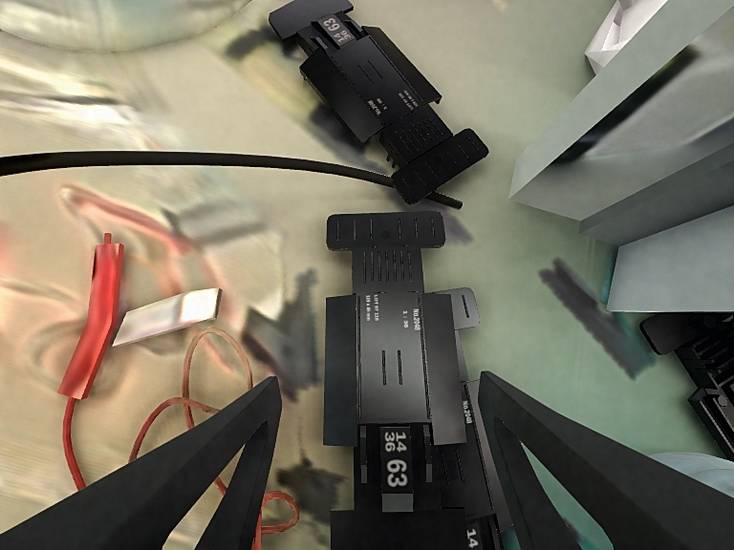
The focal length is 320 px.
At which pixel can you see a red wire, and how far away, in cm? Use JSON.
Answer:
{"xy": [83, 367], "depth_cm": 12.3}

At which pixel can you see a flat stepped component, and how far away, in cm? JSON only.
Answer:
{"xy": [383, 401], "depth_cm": 10.9}

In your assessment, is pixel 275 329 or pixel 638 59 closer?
pixel 638 59

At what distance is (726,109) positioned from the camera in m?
0.091

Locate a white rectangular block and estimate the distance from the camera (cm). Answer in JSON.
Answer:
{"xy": [204, 310], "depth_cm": 13.1}

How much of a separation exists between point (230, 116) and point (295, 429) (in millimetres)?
149

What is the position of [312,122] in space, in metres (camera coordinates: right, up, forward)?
(-0.028, 0.077, 0.161)

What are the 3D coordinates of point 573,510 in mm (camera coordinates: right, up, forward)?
(85, -97, 132)

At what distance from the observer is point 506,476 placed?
0.304ft

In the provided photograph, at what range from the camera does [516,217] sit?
0.160 meters

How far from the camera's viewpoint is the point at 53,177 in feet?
0.468

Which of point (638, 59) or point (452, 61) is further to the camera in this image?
point (452, 61)

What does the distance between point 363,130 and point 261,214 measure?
0.061 meters

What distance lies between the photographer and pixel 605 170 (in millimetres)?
125

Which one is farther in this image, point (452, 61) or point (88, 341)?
point (452, 61)

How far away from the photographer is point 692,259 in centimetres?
12.2

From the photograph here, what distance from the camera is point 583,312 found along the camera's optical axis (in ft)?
0.499

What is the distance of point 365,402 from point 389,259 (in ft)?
0.179

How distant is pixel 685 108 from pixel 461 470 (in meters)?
0.136

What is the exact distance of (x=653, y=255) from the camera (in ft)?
0.458
